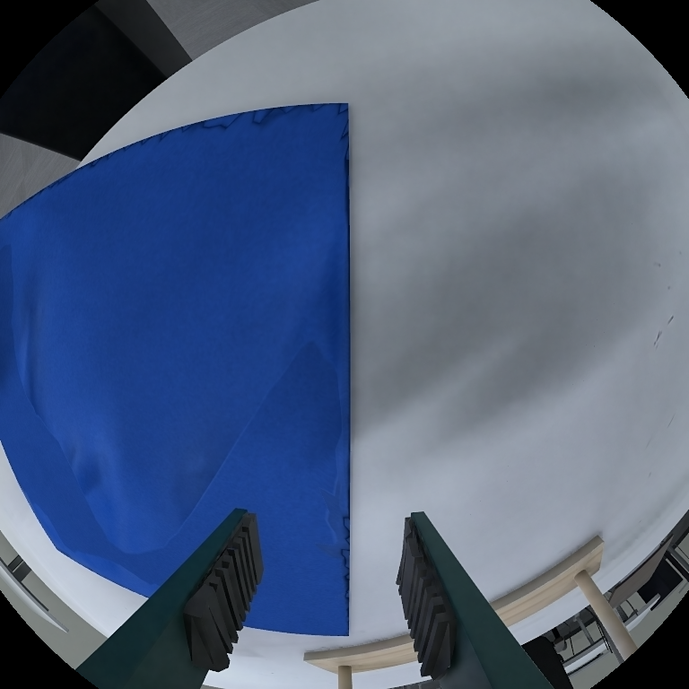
At what distance from the camera does the light wooden rack seen at (583, 562) appear, in centimetres? No need to be exact. Don't use digits. Fifteen centimetres.
How far are point (248, 246) and the light wooden rack seen at (583, 562) from each other, in centimetres? No need to be exact. Don't use digits. Thirty-seven centimetres.
From this vantage point, how far off is point (83, 187), in centimetres? No need to be exact. Don't use digits. Eleven centimetres.
How far would I have to move to get from point (559, 528) to point (117, 518) in a straight line, in centimetres? No need to be exact. Don't use digits. Thirty-five centimetres.
Estimate how far from the lens point (117, 518) is. Give it in centimetres. No need to be exact. Don't use digits. Fifteen centimetres.
For this image, determine the depth of point (559, 528). Give it in centimetres. No need to be exact. Don't use digits. Sixteen centimetres.
When you look at this picture and think about how far things are from the camera, which would you say is nearer, point (248, 246) or point (297, 558)? Point (248, 246).
